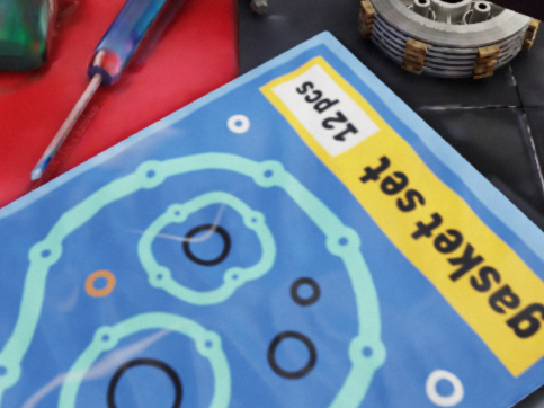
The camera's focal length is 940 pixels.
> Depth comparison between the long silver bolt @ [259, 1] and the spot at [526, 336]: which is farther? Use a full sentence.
Comparing how far the long silver bolt @ [259, 1] and the spot at [526, 336] are from the camera, the farther is the long silver bolt @ [259, 1].
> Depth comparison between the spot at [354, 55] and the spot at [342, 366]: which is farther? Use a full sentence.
Comparing how far the spot at [354, 55] and the spot at [342, 366] are from the camera, the farther is the spot at [354, 55].
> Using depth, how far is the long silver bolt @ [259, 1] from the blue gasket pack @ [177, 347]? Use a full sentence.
The actual distance between the long silver bolt @ [259, 1] and the blue gasket pack @ [177, 347] is close to 0.258 m.
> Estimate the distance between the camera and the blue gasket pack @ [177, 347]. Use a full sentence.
The blue gasket pack @ [177, 347] has a depth from the camera of 0.472 m.
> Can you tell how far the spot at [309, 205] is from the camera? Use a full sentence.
The camera is separated from the spot at [309, 205] by 0.530 m.
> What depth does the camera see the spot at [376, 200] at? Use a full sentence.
In camera coordinates, the spot at [376, 200] has a depth of 0.530 m.
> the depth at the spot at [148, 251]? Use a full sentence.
The range from the camera to the spot at [148, 251] is 0.506 m.
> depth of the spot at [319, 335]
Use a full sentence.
From the lens, the spot at [319, 335] is about 0.476 m away.
